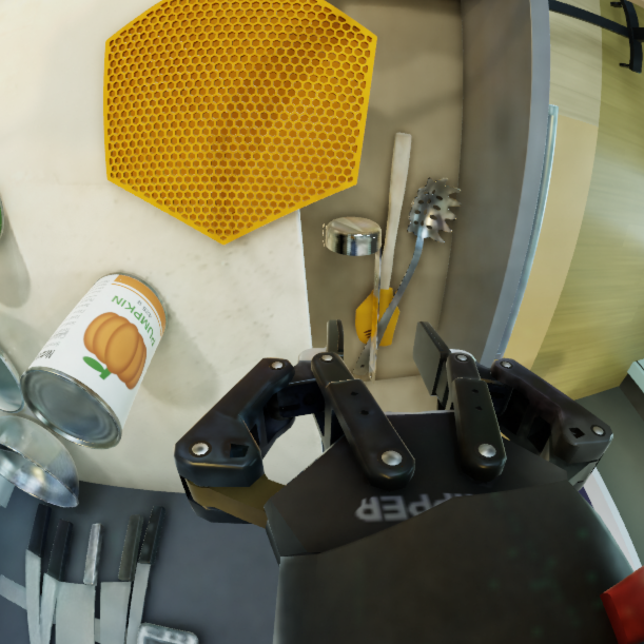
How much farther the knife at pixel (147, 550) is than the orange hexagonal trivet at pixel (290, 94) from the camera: 18 centimetres.
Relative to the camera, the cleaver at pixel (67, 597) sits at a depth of 26 centimetres.
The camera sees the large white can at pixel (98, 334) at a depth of 17 centimetres.
